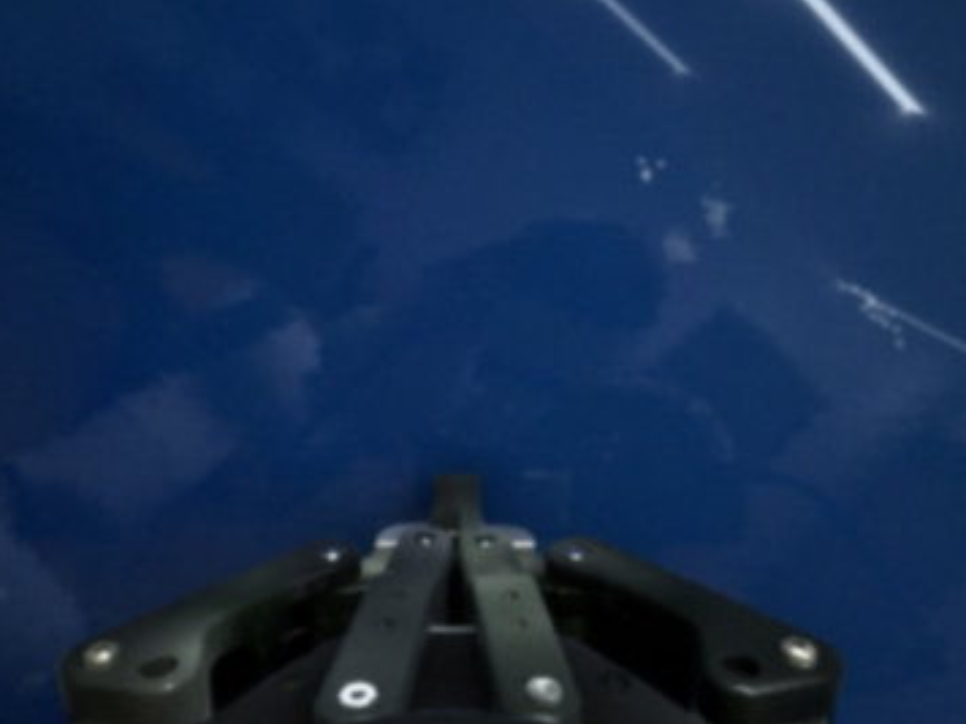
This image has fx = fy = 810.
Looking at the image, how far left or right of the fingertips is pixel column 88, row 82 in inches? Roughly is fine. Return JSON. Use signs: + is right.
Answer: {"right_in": -4}
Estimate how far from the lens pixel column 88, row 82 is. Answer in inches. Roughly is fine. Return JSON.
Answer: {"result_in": 9}
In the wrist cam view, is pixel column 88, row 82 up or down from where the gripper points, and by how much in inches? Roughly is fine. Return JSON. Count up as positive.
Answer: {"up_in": 4}
